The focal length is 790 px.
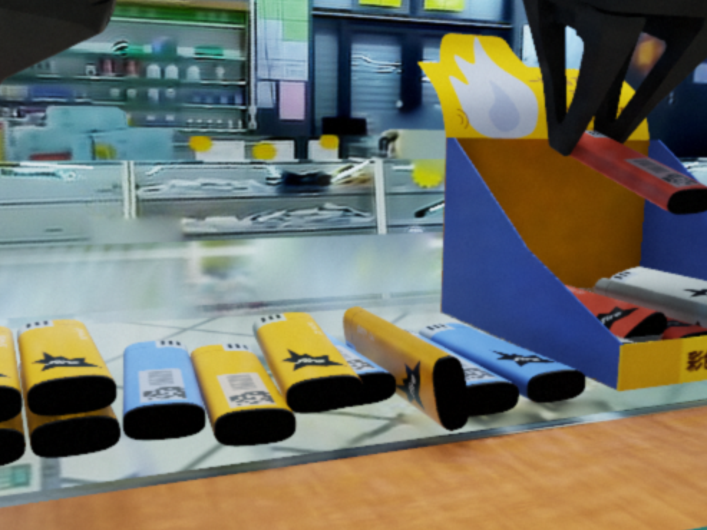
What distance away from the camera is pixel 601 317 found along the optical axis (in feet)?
1.14

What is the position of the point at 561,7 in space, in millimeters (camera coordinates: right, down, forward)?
(94, -116, 358)

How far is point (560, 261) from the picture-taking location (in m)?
0.44

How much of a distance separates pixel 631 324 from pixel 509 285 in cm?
5.4

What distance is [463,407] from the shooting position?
250mm

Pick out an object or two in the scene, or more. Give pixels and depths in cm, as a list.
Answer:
- blue lighter [177,408]: 23.8 cm
- yellow lighter [430,365]: 24.7 cm

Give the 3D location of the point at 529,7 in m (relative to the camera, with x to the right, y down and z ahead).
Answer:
(0.083, -0.121, 0.371)

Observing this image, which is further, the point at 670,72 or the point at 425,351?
the point at 670,72

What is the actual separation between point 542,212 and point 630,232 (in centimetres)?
6.2

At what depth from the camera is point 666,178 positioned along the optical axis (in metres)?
0.34

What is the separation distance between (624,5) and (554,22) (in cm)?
5.5

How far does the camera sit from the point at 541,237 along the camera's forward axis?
0.43 m

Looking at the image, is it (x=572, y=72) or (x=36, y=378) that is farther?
(x=572, y=72)

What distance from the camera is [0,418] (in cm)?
22.0

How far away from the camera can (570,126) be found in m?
0.37

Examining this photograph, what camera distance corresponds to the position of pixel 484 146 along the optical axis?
411 millimetres

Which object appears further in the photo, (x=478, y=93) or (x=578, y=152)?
(x=478, y=93)

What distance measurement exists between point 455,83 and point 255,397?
238mm
